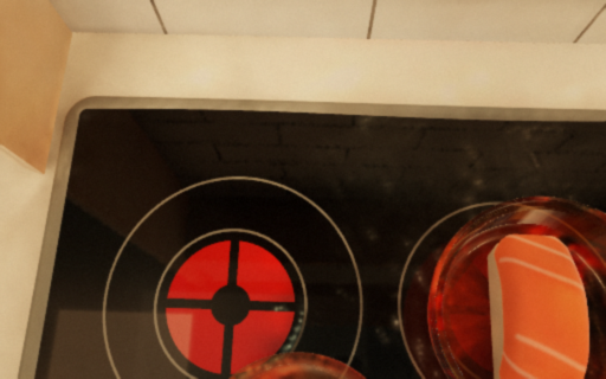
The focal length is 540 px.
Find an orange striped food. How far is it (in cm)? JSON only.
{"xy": [528, 313], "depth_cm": 18.9}
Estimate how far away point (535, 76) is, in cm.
25.6
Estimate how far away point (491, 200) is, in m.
0.23
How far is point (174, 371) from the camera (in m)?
0.21
